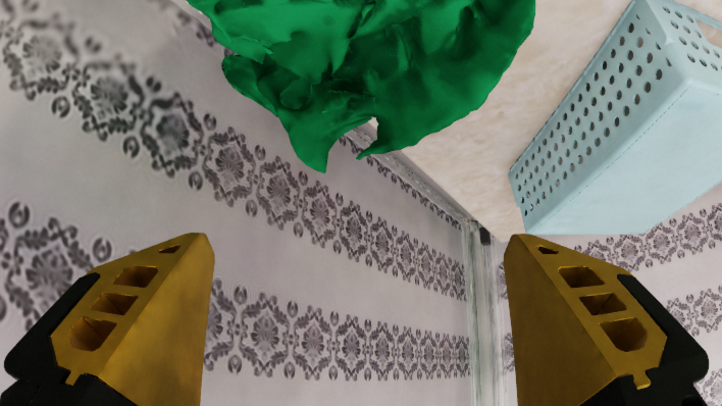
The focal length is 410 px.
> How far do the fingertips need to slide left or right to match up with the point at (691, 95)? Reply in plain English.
Laterally, the point at (691, 95) lies away from the gripper tips by 226 millimetres to the right.
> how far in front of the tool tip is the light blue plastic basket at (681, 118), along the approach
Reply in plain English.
Depth-wise, along the approach, the light blue plastic basket at (681, 118) lies in front of the fingers by 127 millimetres.
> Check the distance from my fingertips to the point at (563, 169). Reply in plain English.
Distance from the fingertips to the point at (563, 169): 310 millimetres.
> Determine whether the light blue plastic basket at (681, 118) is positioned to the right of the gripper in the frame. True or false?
true
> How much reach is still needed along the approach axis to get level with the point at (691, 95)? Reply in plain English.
Along the gripper's pointing direction, the point at (691, 95) lies ahead of the fingertips by 118 millimetres.
